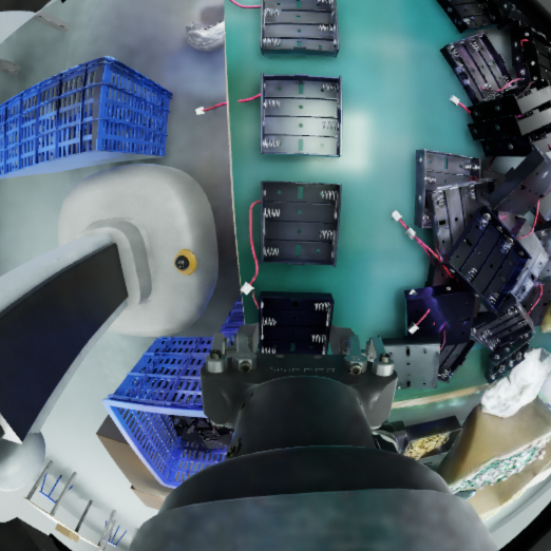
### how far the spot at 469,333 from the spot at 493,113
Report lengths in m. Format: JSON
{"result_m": 0.188}

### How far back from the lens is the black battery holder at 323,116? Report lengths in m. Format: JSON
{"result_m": 0.175}

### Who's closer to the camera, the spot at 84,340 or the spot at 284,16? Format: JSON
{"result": "spot at 284,16"}

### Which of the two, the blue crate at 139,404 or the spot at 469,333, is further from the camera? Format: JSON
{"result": "blue crate at 139,404"}

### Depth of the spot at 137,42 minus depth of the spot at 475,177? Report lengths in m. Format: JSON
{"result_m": 0.523}

